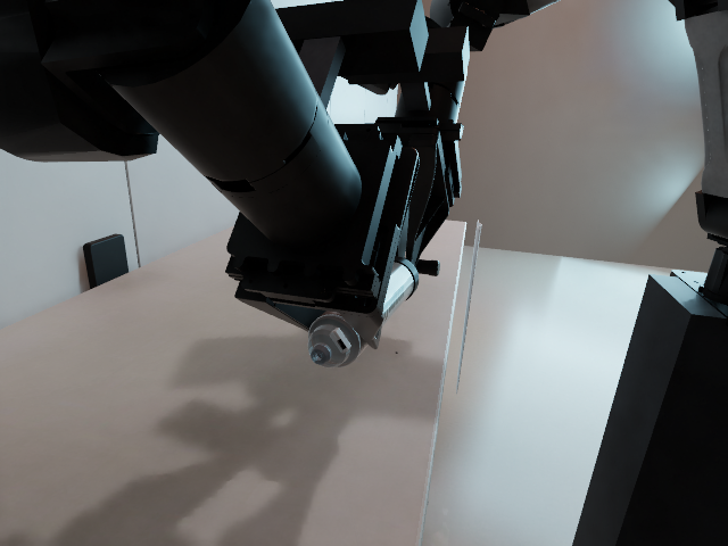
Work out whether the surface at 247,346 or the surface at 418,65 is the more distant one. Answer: surface at 247,346
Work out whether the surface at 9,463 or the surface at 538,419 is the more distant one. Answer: surface at 538,419
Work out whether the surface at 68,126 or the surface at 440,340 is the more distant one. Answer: surface at 440,340
